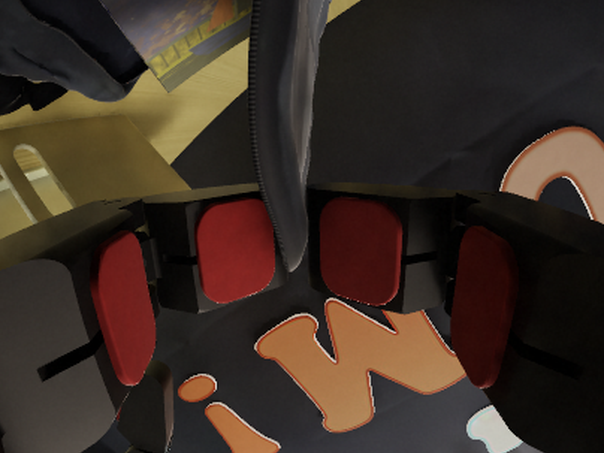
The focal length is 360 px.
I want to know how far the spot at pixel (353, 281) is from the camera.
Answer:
Maybe 0.115 metres.
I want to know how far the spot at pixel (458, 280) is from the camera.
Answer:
Maybe 0.082 metres.
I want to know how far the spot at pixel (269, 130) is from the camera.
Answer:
Maybe 0.085 metres.
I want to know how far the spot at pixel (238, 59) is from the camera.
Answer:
Maybe 0.504 metres.
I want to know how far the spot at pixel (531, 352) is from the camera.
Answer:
Maybe 0.054 metres.
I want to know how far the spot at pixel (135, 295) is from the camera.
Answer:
Maybe 0.080 metres.
